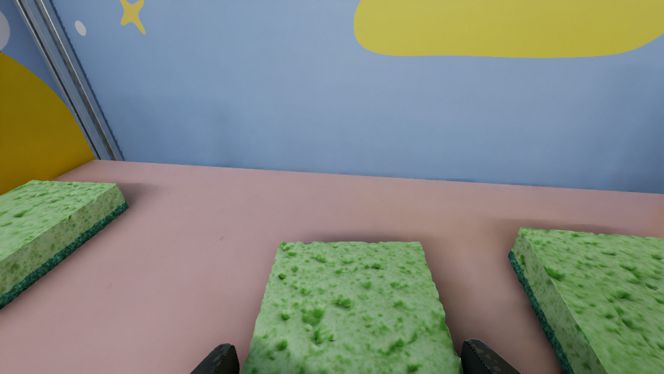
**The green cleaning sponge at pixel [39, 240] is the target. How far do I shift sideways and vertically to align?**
0.162 m left; 0.002 m up

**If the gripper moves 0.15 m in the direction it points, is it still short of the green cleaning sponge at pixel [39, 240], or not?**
no

